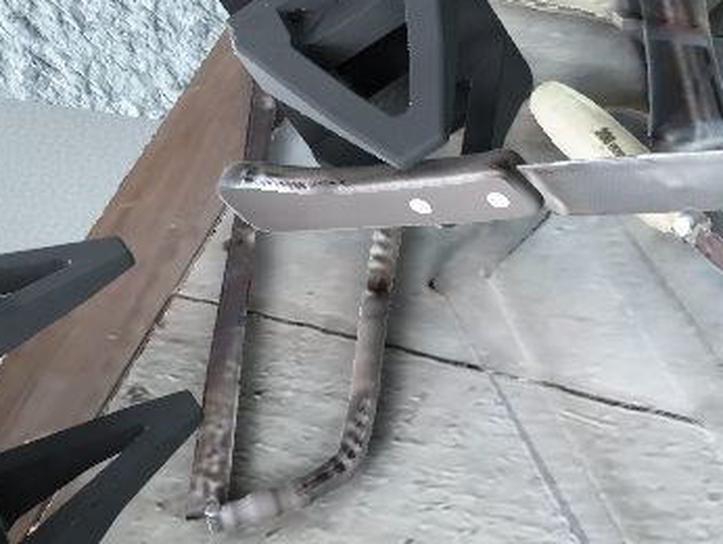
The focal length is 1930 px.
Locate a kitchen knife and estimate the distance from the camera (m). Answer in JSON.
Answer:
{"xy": [350, 199], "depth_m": 0.513}

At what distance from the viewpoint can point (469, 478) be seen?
652 millimetres

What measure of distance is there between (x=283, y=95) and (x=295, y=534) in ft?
0.560

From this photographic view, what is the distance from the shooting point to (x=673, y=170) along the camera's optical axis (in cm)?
46.0

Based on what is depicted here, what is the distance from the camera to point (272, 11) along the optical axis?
1.772 feet

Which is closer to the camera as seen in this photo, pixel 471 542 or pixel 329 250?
pixel 471 542

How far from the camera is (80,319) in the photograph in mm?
715

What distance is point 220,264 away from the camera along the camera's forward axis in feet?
2.393

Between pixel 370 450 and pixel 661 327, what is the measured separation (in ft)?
0.379

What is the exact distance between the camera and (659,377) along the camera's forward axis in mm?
676

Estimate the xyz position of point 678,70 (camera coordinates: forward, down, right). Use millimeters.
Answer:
(748, -78, 123)

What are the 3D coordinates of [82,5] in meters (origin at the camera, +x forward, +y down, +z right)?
(2.099, -0.292, -0.306)

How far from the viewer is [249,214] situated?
537 millimetres

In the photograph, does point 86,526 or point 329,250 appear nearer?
point 86,526

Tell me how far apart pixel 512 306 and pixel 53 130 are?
61.32 inches

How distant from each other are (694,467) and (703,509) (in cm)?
1.7

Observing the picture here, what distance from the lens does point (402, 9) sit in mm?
538

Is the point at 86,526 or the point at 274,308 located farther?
the point at 274,308
